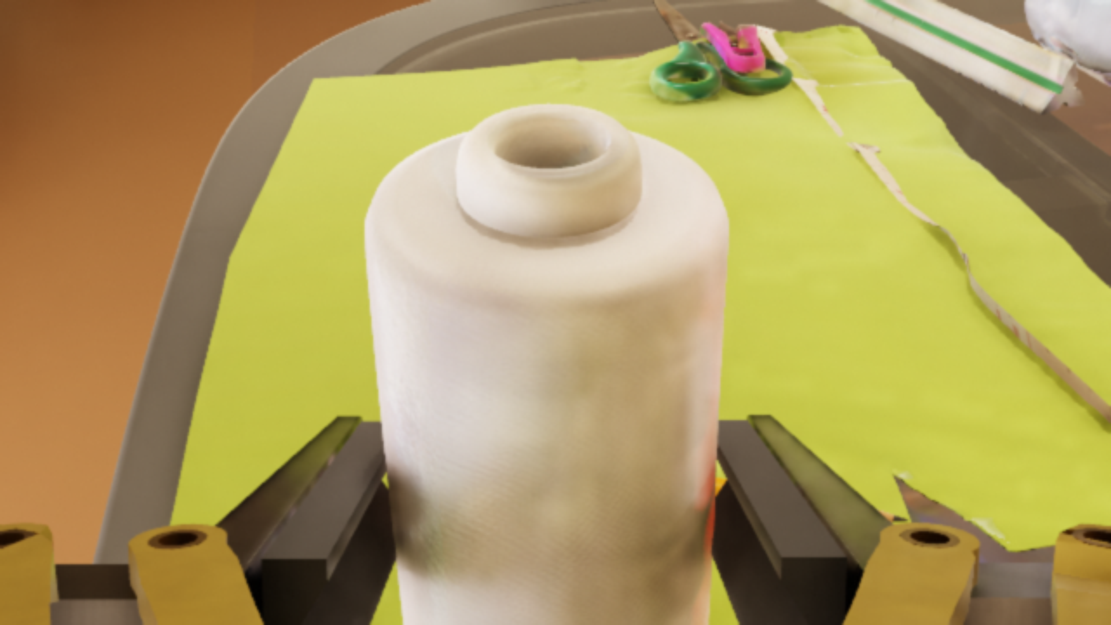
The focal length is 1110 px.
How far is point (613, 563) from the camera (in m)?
0.160
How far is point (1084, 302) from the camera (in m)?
0.372
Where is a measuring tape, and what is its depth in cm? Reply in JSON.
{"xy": [1014, 327], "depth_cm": 35.6}
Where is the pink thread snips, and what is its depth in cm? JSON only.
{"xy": [747, 33], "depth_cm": 55.6}
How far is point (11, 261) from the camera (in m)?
1.835
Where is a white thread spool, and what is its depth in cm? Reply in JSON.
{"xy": [514, 334], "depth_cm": 13.6}
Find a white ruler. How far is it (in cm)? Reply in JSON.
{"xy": [946, 37], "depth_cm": 56.2}
